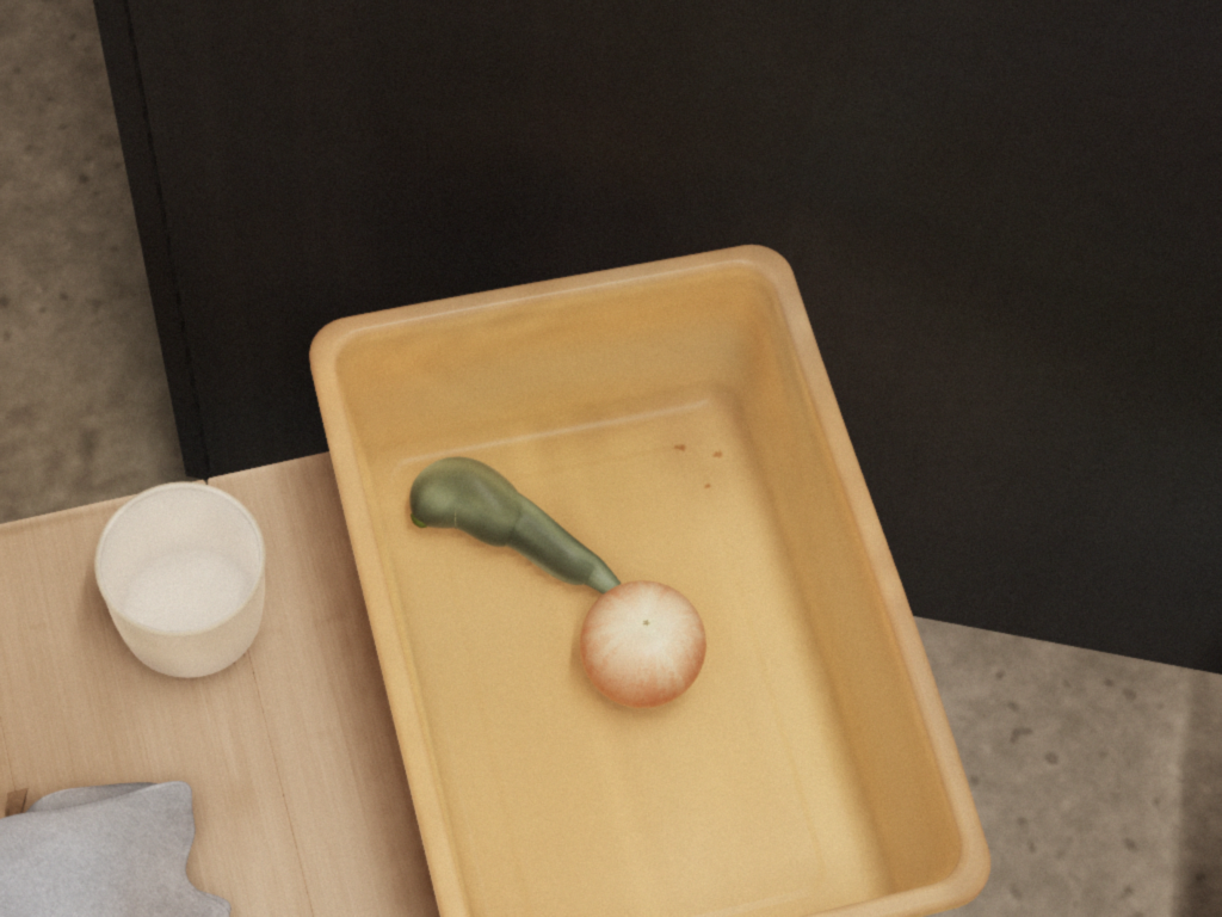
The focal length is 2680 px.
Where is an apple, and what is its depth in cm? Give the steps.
Location: (649, 637)
Endpoints: (642, 580), (642, 708)
Apparent size = 708 - 580 = 128 px
Physical size ~ 7.2 cm
Depth = focal length * physical size / apparent size = 2680 * 7.2 / 128 = 150.8 cm
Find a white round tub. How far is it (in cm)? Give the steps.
Location: (156, 562)
Endpoints: (148, 488), (226, 666)
Apparent size = sqrt((226 - 148)**2 + (666 - 488)**2) = 194 px
Physical size ~ 11.2 cm
Depth = focal length * physical size / apparent size = 2680 * 11.2 / 194 = 154.7 cm
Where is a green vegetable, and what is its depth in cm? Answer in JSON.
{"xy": [470, 485], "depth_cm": 157.0}
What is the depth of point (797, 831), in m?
1.527
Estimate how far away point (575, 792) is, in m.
1.531
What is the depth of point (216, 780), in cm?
152.7
